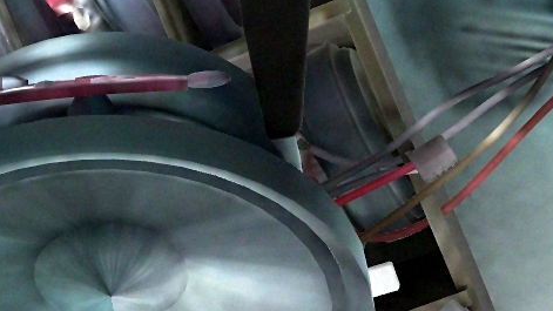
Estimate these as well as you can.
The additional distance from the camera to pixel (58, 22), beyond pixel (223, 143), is 13.2 centimeters.
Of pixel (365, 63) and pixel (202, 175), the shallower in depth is pixel (202, 175).
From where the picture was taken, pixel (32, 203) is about 11.5 centimeters away.
